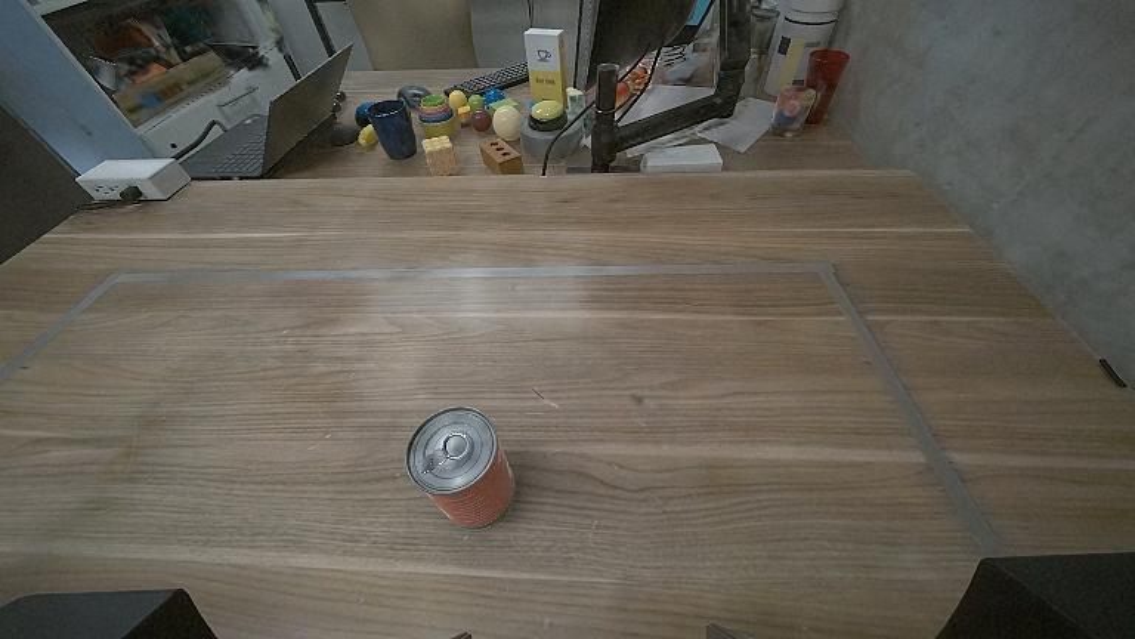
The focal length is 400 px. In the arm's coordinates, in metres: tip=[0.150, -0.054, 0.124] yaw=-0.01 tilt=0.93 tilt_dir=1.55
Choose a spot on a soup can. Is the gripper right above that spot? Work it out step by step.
Soup can: pixel (485, 484)
Spot straight below the gripper: below the picture
Offset right in the picture: about -0.070 m
Offset up in the picture: about 0.096 m
Picture right, in the arm's axes = (cos(yaw), sin(yaw)) = (cos(-0.01), sin(-0.01)) = (1.000, -0.010)
Picture up, in the arm's axes = (-sin(yaw), cos(yaw)) = (0.010, 1.000)
Move = offset right * picture right + offset up * picture up = -0.070 * (1.000, -0.010) + 0.096 * (0.010, 1.000) = (-0.069, 0.097) m
New position = tip + move = (0.150, -0.054) + (-0.069, 0.097) = (0.081, 0.043) m
Length of the move = sqrt((-0.069)^2 + 0.097^2) = 0.119 m
Lined up (within 0.02 m)? 0.119 >= 0.02, so no
